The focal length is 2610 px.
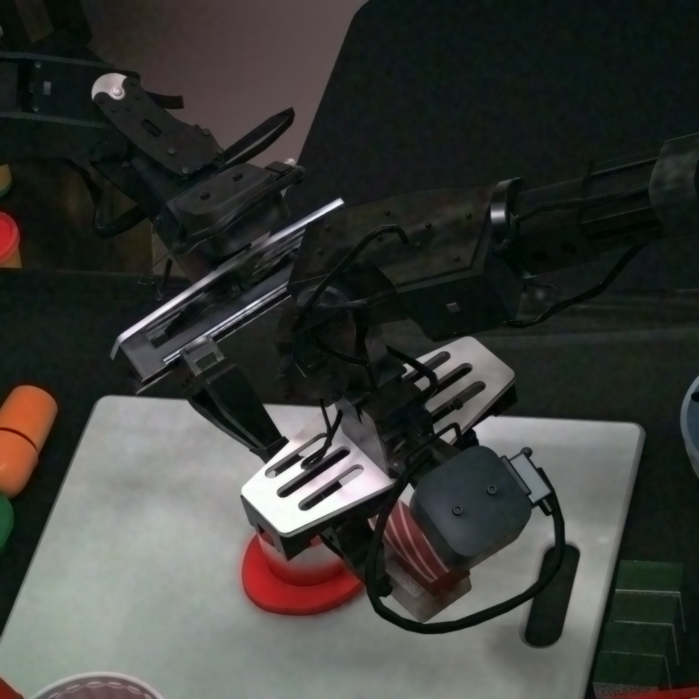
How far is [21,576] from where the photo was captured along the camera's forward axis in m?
1.622

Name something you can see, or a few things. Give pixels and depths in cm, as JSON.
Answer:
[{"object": "red round disc", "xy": [257, 570], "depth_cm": 156.7}, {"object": "dark green block", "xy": [646, 612], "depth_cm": 146.1}]

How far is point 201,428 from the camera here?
5.489 feet

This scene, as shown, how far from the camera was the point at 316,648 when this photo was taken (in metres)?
1.527

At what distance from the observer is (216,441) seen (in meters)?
1.662

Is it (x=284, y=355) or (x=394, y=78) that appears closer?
(x=284, y=355)

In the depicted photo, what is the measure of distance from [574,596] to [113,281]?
0.451 meters

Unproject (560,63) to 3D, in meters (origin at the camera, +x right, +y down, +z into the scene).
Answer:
(0.169, -0.229, 2.094)

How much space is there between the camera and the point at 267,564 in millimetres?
1560

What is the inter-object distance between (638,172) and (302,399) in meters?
0.553

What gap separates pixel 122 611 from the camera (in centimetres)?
157.5

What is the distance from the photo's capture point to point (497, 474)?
1.255 m

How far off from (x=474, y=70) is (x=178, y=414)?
0.542 metres

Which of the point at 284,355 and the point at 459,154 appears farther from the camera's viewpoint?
the point at 459,154

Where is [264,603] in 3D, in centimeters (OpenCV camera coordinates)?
(-5.0, 15.0, 154.8)

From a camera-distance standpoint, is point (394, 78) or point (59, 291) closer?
point (59, 291)

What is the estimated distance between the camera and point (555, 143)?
6.639 ft

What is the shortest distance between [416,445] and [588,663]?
0.879ft
